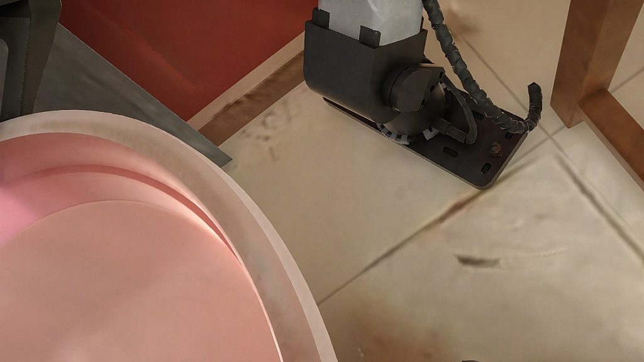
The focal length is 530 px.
Euclidean distance the small wooden stool near <598, 54> to the point at <478, 137> ... 0.139 m
estimated depth of the point at <258, 214> ... 0.140 m
the point at <236, 227> vs the small wooden stool near <598, 54> nearer ... the point at <236, 227>
camera range to the point at <236, 229> ... 0.138 m
